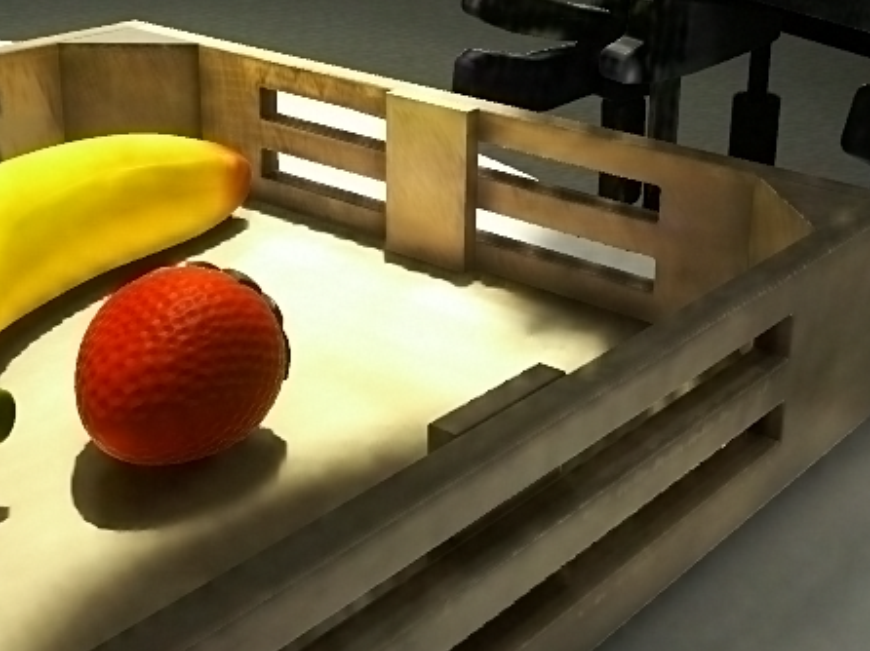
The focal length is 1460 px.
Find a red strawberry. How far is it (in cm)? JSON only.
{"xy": [164, 330], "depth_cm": 29.4}
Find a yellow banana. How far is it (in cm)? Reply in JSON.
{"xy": [69, 213], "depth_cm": 38.1}
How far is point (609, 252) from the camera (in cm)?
45.7
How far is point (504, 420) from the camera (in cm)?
23.4
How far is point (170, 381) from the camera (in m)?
0.289
